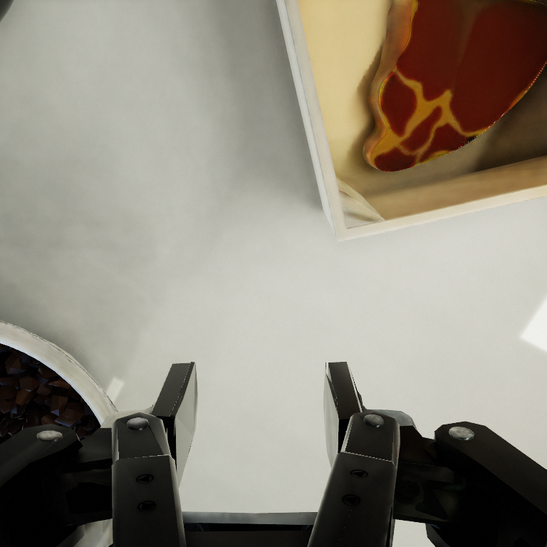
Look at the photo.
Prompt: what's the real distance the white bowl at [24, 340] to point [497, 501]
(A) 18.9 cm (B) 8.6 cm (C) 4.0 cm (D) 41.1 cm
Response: (A)

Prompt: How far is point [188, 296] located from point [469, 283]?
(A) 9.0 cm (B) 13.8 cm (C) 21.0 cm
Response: (B)

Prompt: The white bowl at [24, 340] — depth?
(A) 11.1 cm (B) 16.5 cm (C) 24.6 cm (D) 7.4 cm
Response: (C)

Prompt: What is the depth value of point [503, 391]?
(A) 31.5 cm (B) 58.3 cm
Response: (A)

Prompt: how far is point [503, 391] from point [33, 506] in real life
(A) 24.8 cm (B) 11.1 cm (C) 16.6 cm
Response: (A)

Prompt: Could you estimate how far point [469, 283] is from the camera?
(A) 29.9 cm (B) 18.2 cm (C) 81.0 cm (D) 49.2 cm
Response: (A)

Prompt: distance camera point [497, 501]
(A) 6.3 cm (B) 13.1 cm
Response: (B)

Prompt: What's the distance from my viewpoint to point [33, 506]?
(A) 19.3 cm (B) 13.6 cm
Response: (B)

